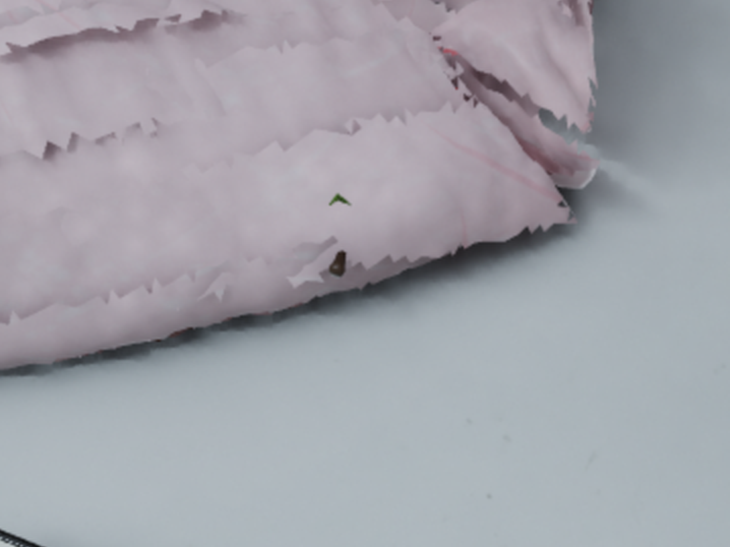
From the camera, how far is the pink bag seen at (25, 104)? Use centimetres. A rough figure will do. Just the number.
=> 43
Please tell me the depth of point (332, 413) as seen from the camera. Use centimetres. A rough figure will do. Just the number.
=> 45
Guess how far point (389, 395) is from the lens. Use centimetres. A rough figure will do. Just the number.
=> 45
